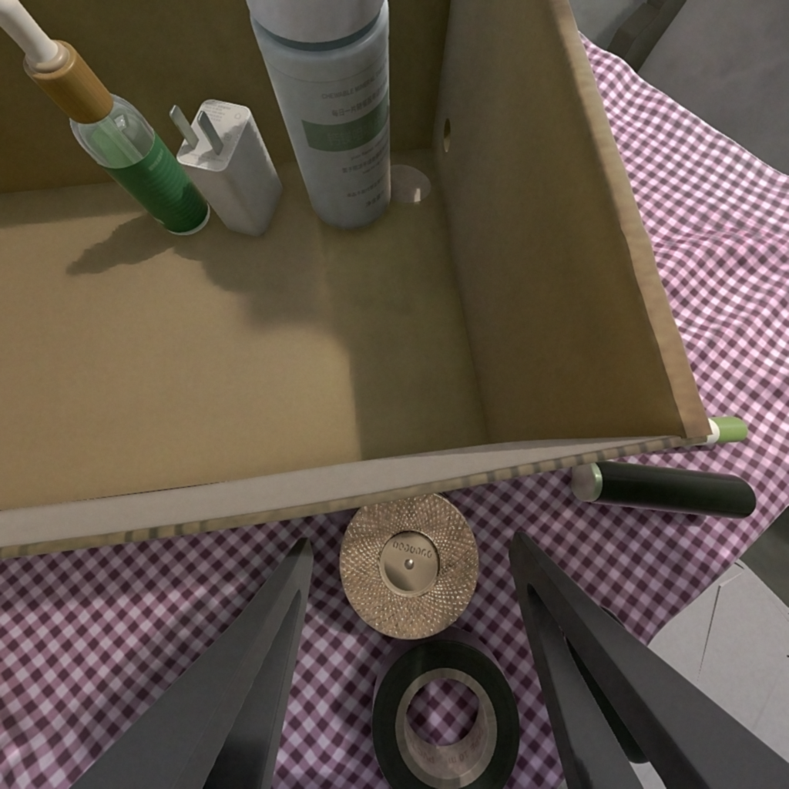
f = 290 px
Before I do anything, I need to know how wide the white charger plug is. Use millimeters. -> ~44 mm
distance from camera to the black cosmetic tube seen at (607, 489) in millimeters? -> ~135 mm
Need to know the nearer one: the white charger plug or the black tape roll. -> the black tape roll
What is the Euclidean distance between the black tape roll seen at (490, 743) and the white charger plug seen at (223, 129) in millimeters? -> ~303 mm
